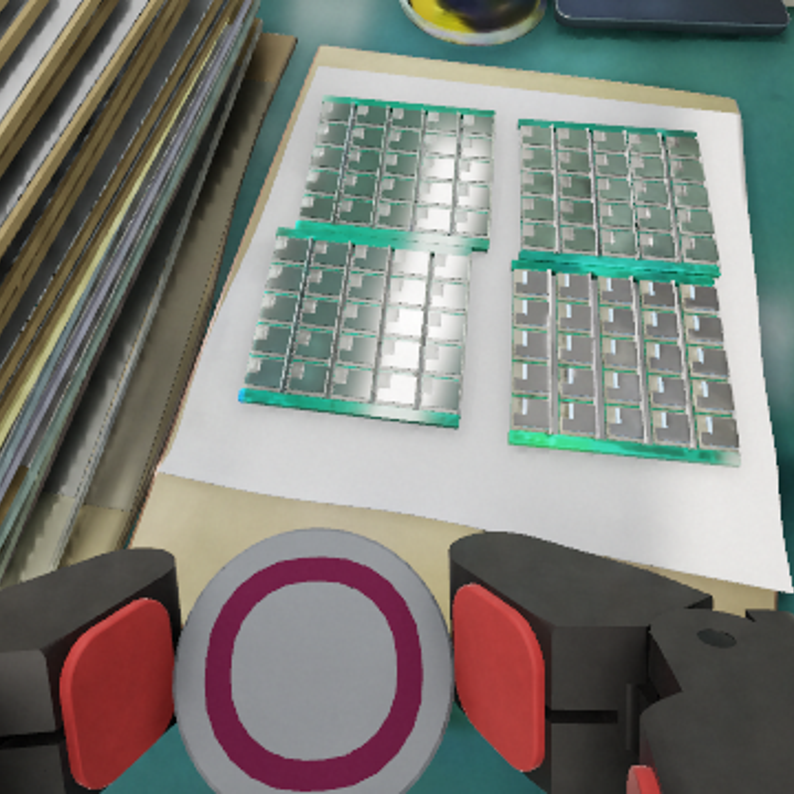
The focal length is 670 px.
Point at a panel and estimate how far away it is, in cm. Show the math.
Position in the image: (658, 256)
Edges: (520, 191), (709, 205)
Apparent span = √((709 - 520)² + (205 - 191)²) = 190 px
Real span ≈ 10.2 cm
Distance = focal length · real span / apparent span = 670 · 10.2 / 190 = 36.0 cm
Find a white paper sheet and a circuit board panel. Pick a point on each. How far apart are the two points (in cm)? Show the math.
White paper sheet: pixel (342, 448), depth ≈ 30.4 cm
Circuit board panel: pixel (702, 331), depth ≈ 32.6 cm
Difference across the image ≈ 18.4 cm
Depth difference = 32.6 - 30.4 = 2.2 cm
Total distance = √(difference across the image² + depth difference²) = √(18.4² + 2.2²) = 18.5 cm
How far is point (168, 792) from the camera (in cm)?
25.0
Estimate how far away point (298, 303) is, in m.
0.333
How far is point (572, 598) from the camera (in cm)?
13.5
